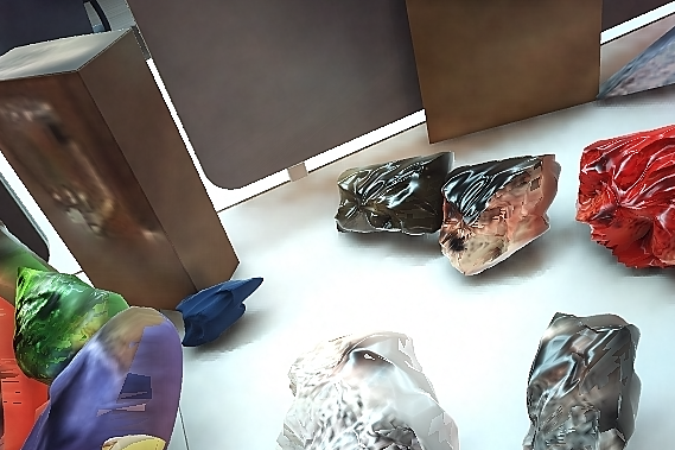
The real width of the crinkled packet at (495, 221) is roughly 85 mm.
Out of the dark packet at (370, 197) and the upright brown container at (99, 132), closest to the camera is the upright brown container.
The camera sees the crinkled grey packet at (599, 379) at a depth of 310 mm.
